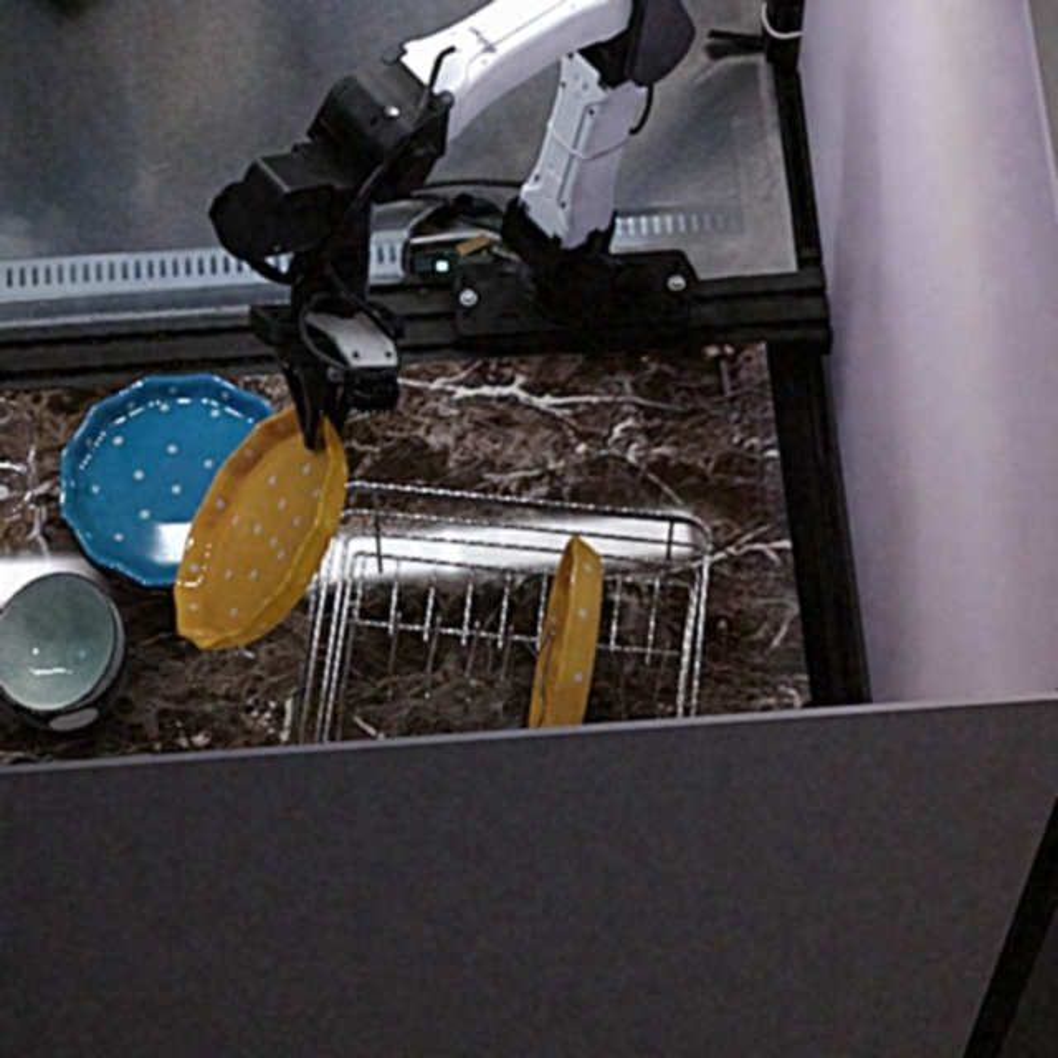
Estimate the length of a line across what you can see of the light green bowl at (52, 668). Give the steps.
Actual size ~ 11.3 cm
Opposite edges: (61, 571), (61, 710)
Size in pixels = 710 - 571 = 139 px
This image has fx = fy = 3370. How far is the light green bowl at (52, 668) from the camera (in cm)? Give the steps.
Distance from the camera = focal length * actual size / size in pixels = 3370 * 11.3 / 139 = 274.0 cm
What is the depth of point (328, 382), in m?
2.501
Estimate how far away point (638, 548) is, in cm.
278.5
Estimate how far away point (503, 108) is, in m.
2.974
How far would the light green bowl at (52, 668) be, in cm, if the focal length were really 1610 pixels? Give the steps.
Distance from the camera = focal length * actual size / size in pixels = 1610 * 11.3 / 139 = 130.9 cm
